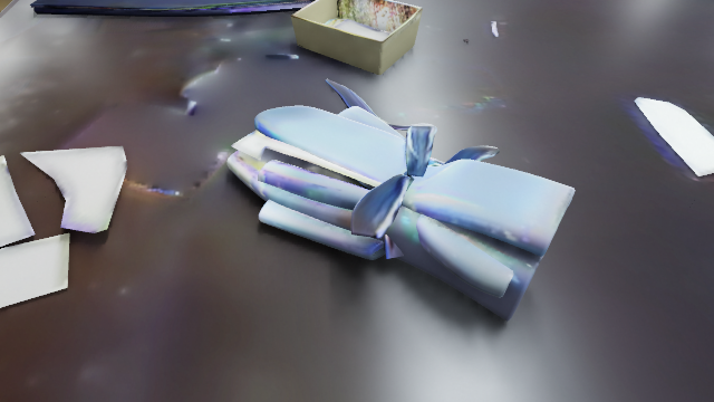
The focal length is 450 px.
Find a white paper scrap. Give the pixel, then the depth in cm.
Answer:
(93,180), 42.4 cm

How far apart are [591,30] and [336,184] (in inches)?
19.57

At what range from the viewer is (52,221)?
39.8 cm

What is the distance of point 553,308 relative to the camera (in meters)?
0.34

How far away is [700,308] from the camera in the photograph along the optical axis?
33.8 centimetres

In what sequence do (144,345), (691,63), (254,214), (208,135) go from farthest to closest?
(691,63), (208,135), (254,214), (144,345)

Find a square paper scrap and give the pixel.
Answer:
(42, 264)

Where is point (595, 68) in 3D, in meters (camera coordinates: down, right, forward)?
(-0.167, 0.300, 0.565)

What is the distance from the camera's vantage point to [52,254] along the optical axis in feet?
1.22

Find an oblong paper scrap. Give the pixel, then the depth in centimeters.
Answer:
[672,116], 49.4 centimeters

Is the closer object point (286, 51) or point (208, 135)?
point (208, 135)

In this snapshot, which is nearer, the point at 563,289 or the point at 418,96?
the point at 563,289

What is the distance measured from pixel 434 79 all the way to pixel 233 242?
1.047ft

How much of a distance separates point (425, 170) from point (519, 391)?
16.9cm

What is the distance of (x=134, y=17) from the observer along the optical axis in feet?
2.18

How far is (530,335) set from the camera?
324mm

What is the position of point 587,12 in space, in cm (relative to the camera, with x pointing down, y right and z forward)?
(-28.1, 34.4, 66.9)

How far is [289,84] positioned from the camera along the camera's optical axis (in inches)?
21.39

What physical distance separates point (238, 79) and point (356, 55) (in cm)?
14.9

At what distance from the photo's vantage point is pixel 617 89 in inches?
20.99
